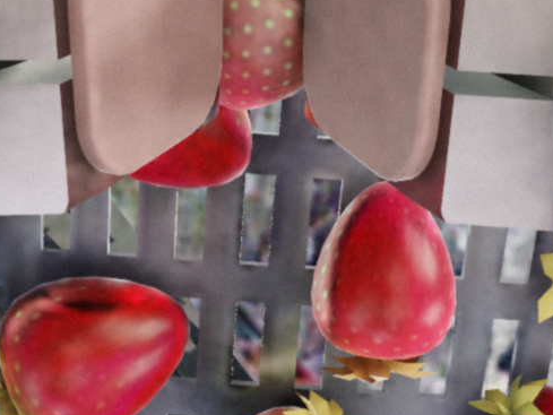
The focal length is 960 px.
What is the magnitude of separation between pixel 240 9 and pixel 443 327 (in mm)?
85

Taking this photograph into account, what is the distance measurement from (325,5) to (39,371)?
0.320 feet

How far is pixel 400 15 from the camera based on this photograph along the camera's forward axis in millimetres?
105

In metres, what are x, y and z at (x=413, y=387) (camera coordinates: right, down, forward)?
(0.032, 0.041, 0.219)

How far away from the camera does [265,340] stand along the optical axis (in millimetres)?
216

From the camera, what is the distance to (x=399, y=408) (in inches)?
8.69

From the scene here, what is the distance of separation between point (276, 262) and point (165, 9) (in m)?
0.104

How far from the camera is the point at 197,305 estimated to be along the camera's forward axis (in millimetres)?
487

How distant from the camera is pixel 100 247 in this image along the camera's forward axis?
0.208 m

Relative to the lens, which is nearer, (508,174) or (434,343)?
(508,174)

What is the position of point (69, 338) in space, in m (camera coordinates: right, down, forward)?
(-0.040, 0.025, 0.183)

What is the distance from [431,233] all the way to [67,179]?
9.8cm

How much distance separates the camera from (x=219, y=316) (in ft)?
0.701

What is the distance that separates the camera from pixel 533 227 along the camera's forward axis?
0.107 m

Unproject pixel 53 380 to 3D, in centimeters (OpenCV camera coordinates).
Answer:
(-4.2, 3.3, 18.2)

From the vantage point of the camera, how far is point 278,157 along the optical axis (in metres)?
0.203

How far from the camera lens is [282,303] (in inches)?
8.38

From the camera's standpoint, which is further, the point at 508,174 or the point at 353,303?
the point at 353,303

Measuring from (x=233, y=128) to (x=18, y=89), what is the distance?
0.082 m

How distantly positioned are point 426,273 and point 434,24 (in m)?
0.090
